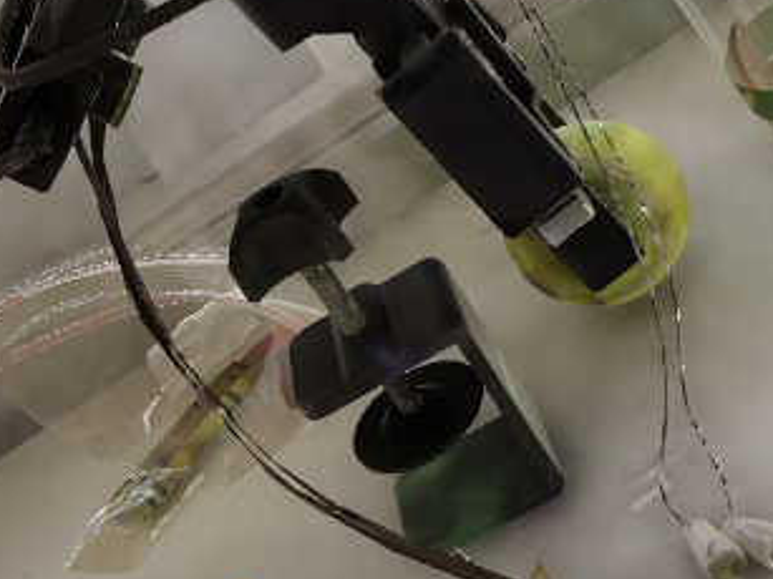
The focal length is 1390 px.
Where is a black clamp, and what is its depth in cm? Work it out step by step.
Pixel: (419, 416)
Edges: (272, 183), (496, 528)
Size in the image = √((496 − 272)² + (528 − 183)²) = 411 px
Real size ≈ 12.5 cm
Depth = focal length × real size / size in the image = 1390 × 12.5 / 411 = 42.3 cm
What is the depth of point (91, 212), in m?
0.608
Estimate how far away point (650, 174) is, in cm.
44.3
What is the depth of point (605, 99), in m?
0.599
